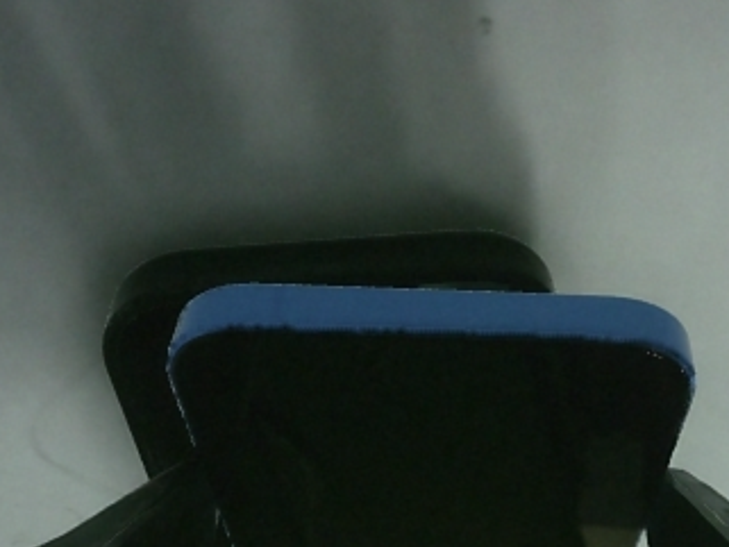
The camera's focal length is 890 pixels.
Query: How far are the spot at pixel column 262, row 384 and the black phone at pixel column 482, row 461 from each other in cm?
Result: 3.5 cm
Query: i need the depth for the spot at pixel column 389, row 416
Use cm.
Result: 12.4 cm
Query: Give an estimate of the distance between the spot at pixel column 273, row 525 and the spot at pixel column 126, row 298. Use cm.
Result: 4.5 cm
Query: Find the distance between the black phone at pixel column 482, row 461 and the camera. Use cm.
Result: 13.0 cm
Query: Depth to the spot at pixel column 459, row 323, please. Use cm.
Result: 11.1 cm
